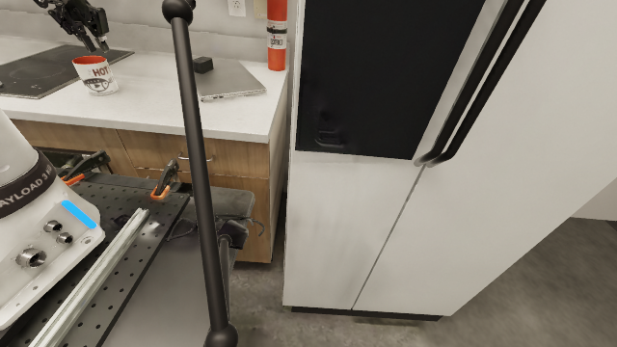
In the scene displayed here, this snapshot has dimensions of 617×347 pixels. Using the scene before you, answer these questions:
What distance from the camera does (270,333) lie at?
1.08 meters

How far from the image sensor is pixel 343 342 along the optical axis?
1081 millimetres

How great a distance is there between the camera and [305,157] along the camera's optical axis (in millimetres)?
551

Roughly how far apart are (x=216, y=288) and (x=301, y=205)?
0.46 meters

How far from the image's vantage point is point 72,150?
0.78 m

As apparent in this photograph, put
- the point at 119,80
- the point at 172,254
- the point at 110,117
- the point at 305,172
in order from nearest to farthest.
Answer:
the point at 172,254 < the point at 305,172 < the point at 110,117 < the point at 119,80

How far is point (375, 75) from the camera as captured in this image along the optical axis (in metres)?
0.43

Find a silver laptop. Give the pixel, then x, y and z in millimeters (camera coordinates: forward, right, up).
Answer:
(219, 79), at (909, -331, 349)

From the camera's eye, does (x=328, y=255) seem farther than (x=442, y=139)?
Yes

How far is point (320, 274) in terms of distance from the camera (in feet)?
2.90

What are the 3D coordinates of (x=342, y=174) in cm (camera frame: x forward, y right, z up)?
(58.1, 8.1, -0.3)

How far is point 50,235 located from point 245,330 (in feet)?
3.12

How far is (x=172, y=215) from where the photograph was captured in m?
0.50

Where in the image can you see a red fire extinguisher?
[274,47]

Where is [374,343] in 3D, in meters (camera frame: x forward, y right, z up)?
(1.089, 0.294, -0.757)

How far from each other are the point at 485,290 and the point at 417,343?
53.1 cm

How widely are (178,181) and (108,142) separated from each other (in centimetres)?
34.8

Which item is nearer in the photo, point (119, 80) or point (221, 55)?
point (119, 80)

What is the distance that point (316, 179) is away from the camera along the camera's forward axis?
0.59 m

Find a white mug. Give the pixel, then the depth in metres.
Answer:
[101,82], 0.754 metres
